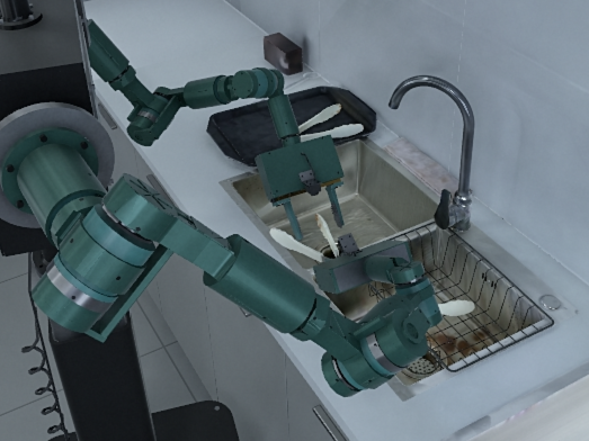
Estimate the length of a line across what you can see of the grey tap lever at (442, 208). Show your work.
Actual size ≈ 7.7 cm
Edges: (441, 195), (445, 229)
Apparent size = sqrt((445 - 441)^2 + (229 - 195)^2) = 34 px
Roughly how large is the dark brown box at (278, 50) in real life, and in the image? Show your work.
Actual size ≈ 15.7 cm
Edges: (263, 38), (302, 69)
Apparent size = sqrt((302 - 263)^2 + (69 - 38)^2) = 50 px
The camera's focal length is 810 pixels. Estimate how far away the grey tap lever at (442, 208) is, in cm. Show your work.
Distance = focal length * actual size / apparent size = 810 * 7.7 / 34 = 183.4 cm
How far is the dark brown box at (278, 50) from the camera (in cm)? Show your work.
Distance = focal length * actual size / apparent size = 810 * 15.7 / 50 = 254.3 cm
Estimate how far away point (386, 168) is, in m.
2.035
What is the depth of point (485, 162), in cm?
182.0
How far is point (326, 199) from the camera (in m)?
2.158
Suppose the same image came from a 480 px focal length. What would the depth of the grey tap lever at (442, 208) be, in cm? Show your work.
Distance = focal length * actual size / apparent size = 480 * 7.7 / 34 = 108.7 cm
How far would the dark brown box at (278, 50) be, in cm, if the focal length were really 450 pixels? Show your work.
Distance = focal length * actual size / apparent size = 450 * 15.7 / 50 = 141.3 cm
